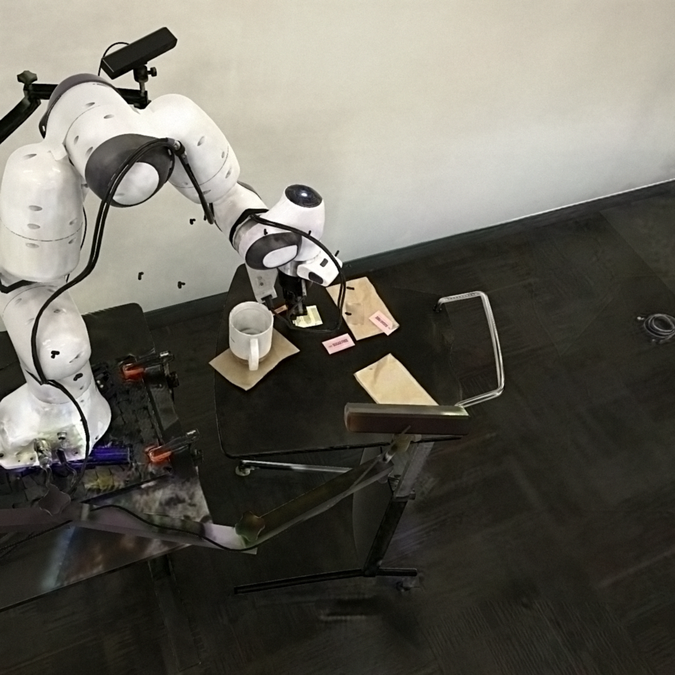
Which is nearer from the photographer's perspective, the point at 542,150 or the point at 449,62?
the point at 449,62

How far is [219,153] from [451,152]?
5.856 feet

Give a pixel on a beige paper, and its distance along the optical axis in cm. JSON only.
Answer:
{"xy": [362, 302], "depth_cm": 164.3}

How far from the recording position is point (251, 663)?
2069 mm

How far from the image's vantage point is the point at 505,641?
219.4 cm

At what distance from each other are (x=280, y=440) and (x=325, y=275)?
0.332m

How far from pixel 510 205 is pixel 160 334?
158.5 cm

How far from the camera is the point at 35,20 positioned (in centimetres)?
168.5

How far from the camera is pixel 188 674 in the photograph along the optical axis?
6.664ft

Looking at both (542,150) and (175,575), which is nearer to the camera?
(175,575)

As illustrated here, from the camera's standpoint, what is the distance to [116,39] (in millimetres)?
1803

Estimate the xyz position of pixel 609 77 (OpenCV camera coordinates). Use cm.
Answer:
(104.2, -99.4, 274.6)

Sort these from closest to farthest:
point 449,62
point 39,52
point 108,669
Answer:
point 39,52 < point 108,669 < point 449,62

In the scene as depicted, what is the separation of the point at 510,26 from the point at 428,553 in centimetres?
173.2

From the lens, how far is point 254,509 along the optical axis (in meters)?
2.352

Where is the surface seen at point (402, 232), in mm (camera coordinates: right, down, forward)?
(265, -431, 2942)

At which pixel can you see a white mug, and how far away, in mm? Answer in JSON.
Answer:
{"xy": [251, 352], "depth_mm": 1399}

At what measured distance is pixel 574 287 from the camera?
3151 millimetres

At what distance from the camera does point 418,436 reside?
101.6 cm
